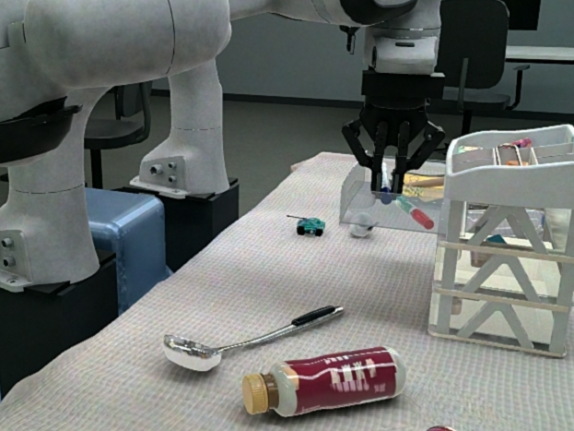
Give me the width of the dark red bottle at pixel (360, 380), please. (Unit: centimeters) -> 5.3 centimeters
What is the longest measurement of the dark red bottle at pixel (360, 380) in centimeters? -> 15.0 centimeters
